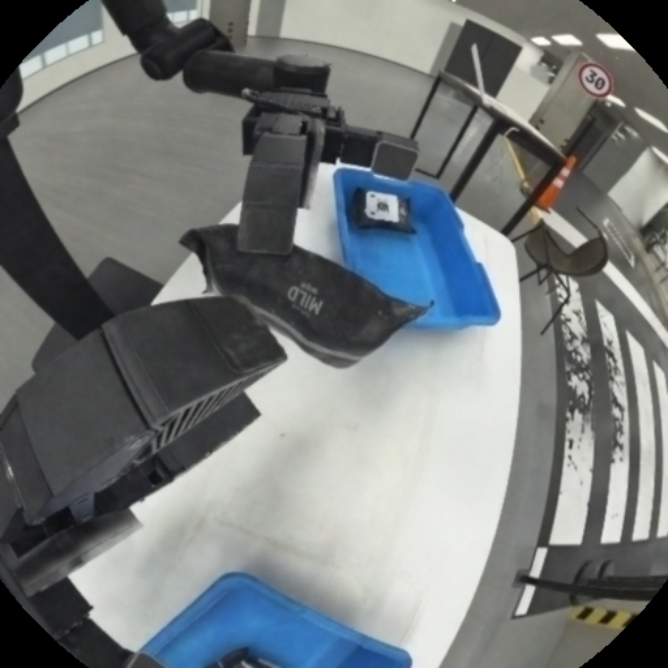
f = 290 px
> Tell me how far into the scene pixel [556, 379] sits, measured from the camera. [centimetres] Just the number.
143.4
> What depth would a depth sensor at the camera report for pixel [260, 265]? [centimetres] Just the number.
12.6
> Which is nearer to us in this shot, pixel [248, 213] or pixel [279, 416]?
pixel [248, 213]
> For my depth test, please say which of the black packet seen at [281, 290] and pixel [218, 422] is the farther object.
pixel [218, 422]
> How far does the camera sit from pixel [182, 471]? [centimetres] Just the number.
13.8
